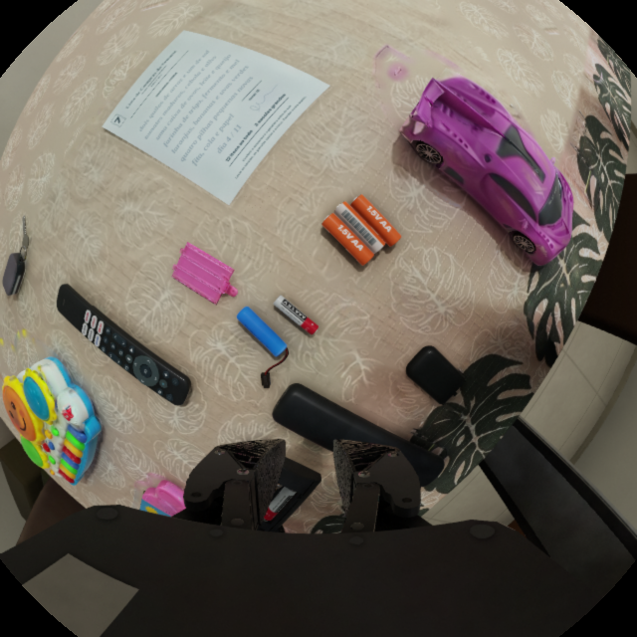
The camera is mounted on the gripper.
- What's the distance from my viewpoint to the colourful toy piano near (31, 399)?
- The distance from the camera to the colourful toy piano near (31, 399) is 20.2 cm.
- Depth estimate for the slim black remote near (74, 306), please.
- Looking through the camera, the slim black remote near (74, 306) is about 22.6 cm away.
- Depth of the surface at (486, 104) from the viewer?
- From the lens, the surface at (486, 104) is about 15.6 cm away.
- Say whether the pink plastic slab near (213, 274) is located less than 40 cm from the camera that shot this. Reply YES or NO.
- YES.
